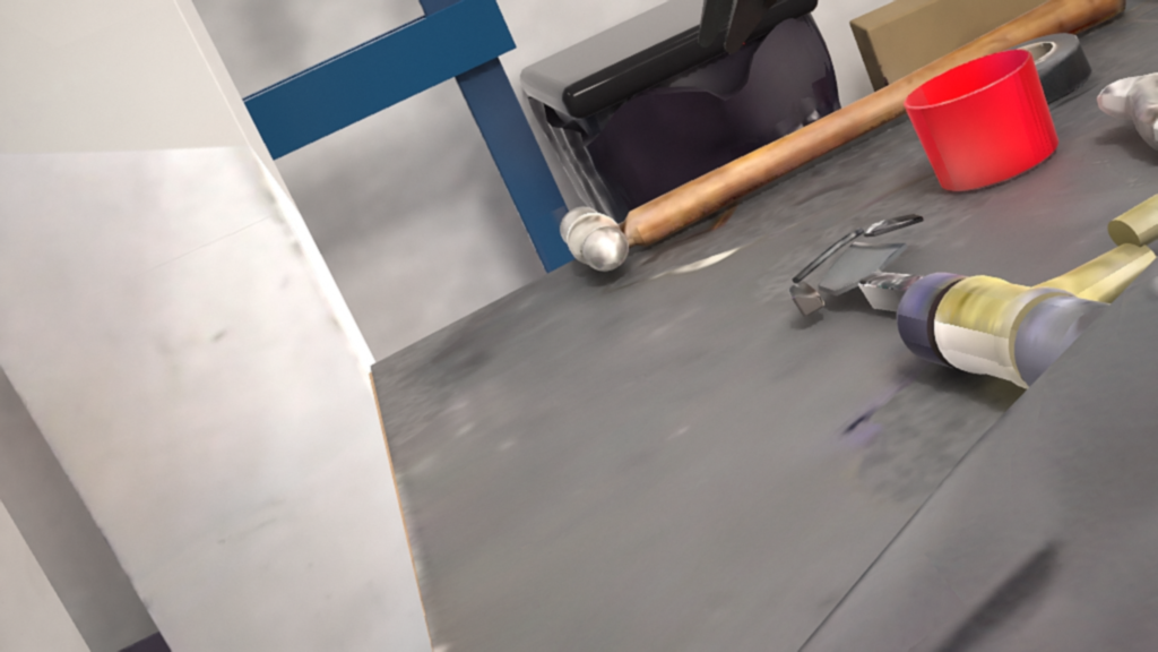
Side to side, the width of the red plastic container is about 5.5 cm.
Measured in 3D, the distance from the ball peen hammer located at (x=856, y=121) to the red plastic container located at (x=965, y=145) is 15.8 cm.
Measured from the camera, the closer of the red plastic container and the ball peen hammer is the red plastic container.
